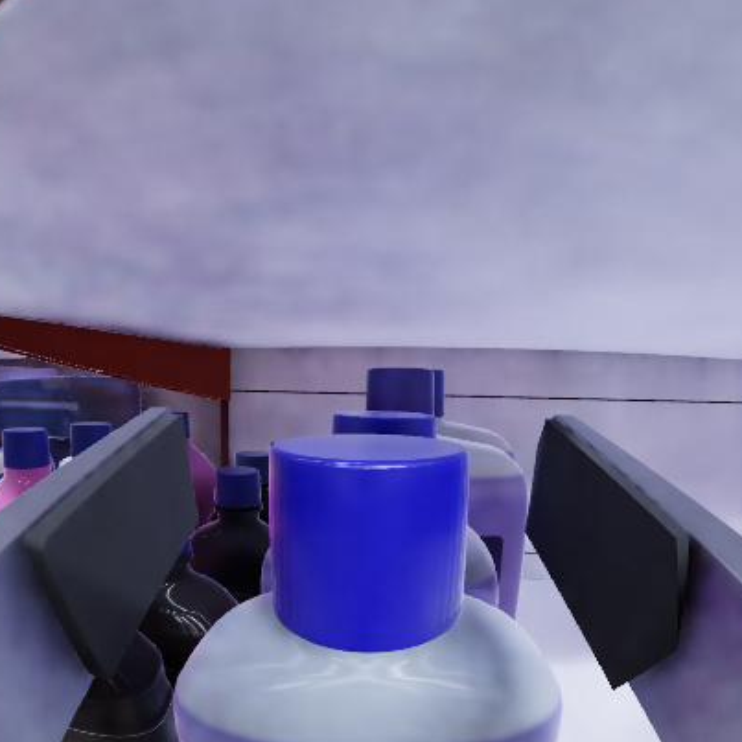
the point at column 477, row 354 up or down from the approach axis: down
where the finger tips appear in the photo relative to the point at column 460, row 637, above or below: above
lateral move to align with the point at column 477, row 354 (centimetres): 14 to the right
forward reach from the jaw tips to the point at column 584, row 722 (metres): 0.07
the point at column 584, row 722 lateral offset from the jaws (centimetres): 16 to the right
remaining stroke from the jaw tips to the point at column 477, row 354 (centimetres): 42
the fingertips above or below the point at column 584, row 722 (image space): above
